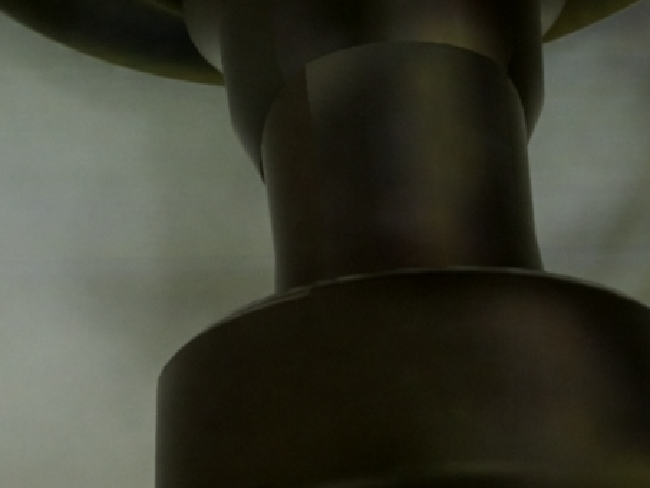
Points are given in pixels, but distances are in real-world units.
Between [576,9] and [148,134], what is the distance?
4.6 centimetres

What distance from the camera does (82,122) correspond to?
12.3 centimetres

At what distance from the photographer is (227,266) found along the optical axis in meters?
0.15

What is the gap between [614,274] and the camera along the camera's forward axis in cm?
16.2

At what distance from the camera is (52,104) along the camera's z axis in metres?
0.12

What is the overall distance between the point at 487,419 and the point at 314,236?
0.050 feet

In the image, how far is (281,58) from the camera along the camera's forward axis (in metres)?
0.06

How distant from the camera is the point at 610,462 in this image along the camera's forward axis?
0.05 metres

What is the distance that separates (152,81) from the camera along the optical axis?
0.384 ft

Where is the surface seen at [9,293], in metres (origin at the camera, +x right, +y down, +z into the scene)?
(-0.040, 0.006, 0.157)

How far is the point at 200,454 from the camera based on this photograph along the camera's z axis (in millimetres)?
51

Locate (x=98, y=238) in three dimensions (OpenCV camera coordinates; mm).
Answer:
(-26, -1, 145)

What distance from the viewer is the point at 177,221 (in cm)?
14.3

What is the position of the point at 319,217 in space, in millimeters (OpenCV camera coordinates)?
(0, -1, 60)

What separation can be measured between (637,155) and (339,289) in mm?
92

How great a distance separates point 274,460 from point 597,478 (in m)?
0.01
